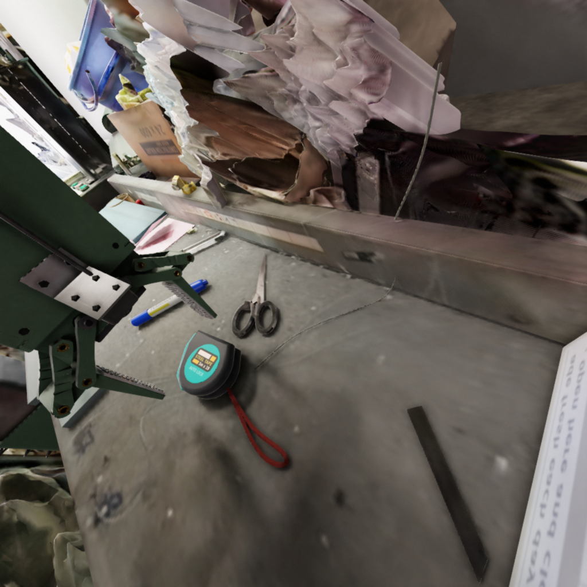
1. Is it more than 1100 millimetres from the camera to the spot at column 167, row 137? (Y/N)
N.
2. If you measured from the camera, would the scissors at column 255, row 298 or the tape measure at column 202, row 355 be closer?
The tape measure.
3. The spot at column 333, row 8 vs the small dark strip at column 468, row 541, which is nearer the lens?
The small dark strip at column 468, row 541.
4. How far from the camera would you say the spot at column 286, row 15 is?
About 226 millimetres.
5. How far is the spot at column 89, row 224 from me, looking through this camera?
About 150 millimetres.
